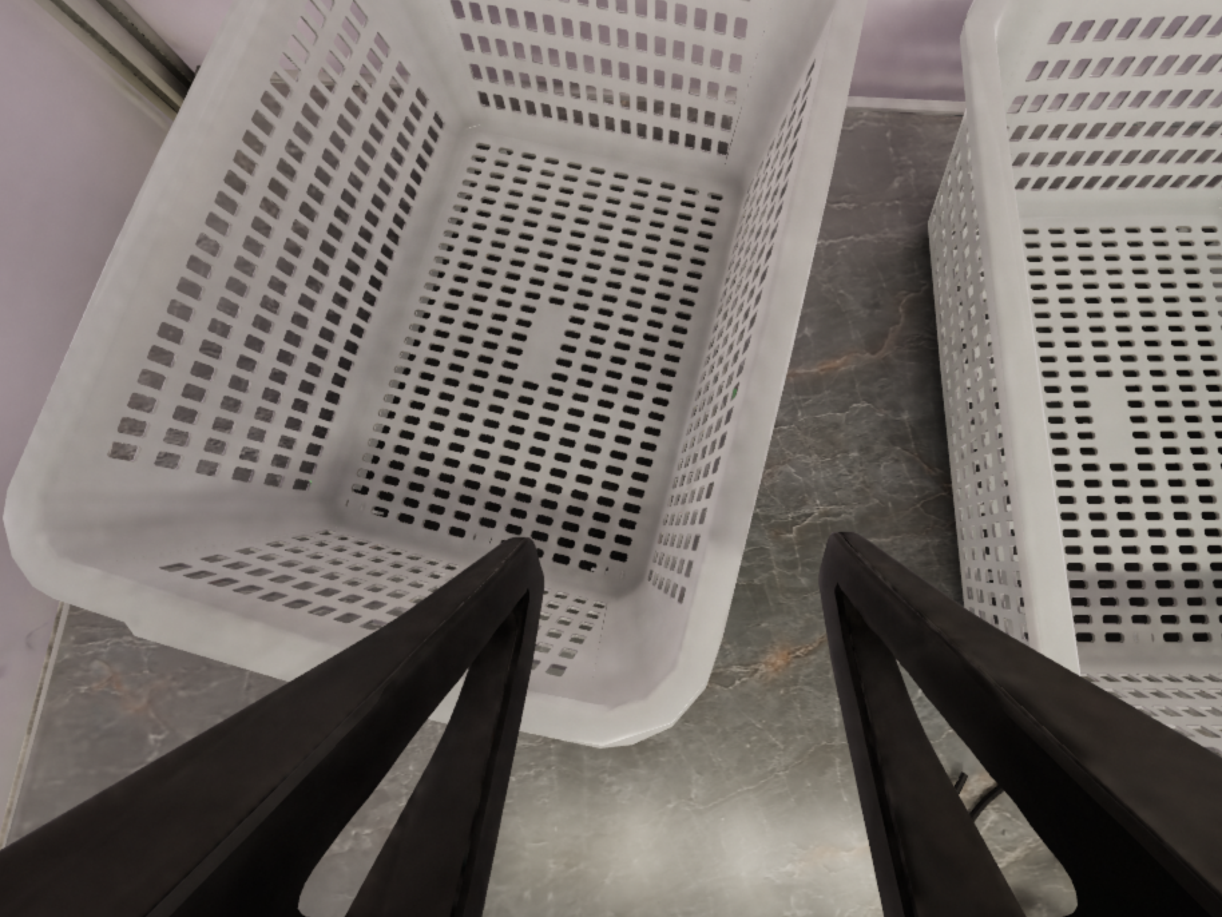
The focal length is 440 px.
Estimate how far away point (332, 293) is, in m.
0.243
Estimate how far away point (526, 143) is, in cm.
29.3
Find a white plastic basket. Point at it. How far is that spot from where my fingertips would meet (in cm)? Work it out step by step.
Where the fingertips would meet: at (678, 566), depth ≈ 9.3 cm
White plastic basket: at (92, 526), depth ≈ 17.2 cm
Forward = object depth − fingertip depth = 17.2 − 9.3 = 7.9 cm
Right of the fingertips ≈ -22.6 cm
Down from the fingertips ≈ -0.2 cm
Straight-line distance = √(forward² + right² + down²) = √(7.9² + (-22.6)² + (-0.2)²) = 23.9 cm
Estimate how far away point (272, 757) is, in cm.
3.8
